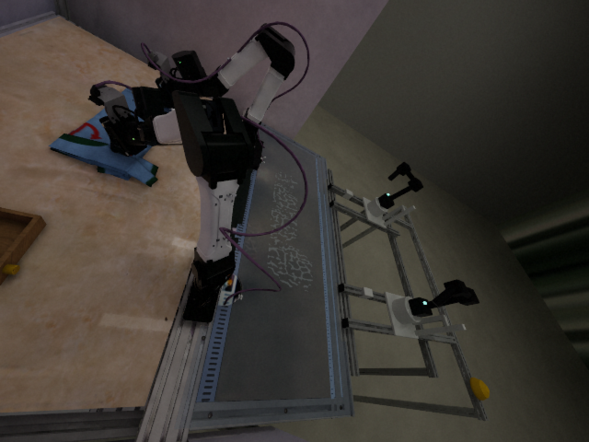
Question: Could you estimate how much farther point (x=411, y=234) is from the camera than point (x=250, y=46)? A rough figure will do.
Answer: 0.80 m

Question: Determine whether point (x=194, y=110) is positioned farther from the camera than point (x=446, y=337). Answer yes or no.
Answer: No

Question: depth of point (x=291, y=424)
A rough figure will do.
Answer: 1.17 m

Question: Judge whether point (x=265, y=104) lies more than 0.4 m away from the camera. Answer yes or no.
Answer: Yes

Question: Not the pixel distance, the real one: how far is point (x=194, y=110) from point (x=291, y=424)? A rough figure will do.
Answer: 1.57 m

